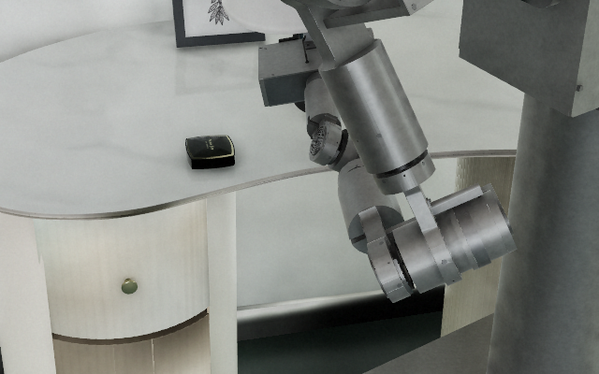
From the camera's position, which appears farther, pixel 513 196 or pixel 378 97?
pixel 513 196

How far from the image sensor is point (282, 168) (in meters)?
1.709

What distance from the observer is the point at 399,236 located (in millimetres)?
1181

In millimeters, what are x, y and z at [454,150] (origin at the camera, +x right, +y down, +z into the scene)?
(230, -55, 1765)

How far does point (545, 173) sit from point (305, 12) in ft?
1.349

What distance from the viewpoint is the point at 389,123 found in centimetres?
112.3

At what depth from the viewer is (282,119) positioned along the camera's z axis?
1.837m

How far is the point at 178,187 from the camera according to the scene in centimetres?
166.0

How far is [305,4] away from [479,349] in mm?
953

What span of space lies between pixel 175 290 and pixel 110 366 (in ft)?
0.531

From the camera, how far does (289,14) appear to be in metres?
1.483

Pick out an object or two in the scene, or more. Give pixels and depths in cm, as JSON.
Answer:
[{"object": "black square powder compact", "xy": [220, 149], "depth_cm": 170.8}]

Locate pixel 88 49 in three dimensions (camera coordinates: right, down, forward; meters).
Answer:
(-0.361, -0.236, 2.038)

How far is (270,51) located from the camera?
61.10 inches

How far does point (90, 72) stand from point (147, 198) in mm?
410

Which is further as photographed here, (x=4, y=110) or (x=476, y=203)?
(x=4, y=110)

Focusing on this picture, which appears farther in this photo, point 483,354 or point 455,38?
point 455,38

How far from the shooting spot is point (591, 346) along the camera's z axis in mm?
1483
